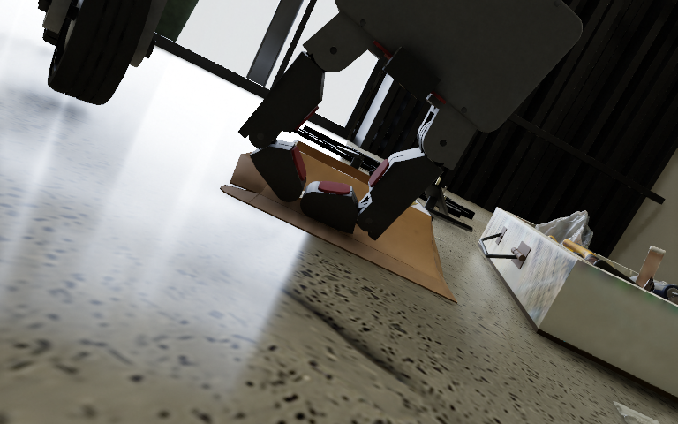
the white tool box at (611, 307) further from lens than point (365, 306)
Yes.
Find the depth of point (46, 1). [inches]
15.4
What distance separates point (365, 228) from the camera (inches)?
17.1
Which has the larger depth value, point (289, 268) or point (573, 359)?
point (573, 359)
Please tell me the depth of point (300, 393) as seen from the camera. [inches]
7.1
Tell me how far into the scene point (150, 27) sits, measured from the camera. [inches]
16.8
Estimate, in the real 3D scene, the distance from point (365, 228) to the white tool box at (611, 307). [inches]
9.5
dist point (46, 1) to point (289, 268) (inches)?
12.2
